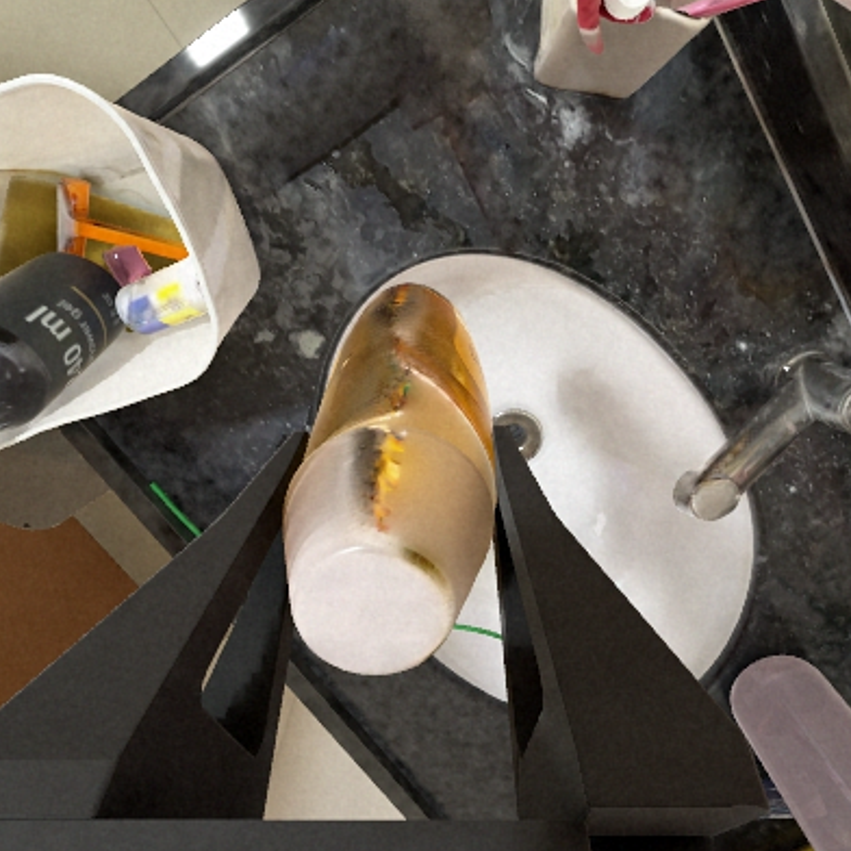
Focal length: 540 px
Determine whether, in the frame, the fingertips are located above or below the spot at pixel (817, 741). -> In the frame, the fingertips are above the spot at pixel (817, 741).
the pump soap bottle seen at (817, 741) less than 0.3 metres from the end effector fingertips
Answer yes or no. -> No.
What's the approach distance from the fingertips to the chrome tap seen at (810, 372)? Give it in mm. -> Roughly 157 millimetres ahead of the tips.
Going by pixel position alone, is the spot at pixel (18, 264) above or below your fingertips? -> In the photo, the spot at pixel (18, 264) is above the fingertips.
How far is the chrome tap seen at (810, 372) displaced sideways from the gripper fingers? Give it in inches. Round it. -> Roughly 9 inches to the right.
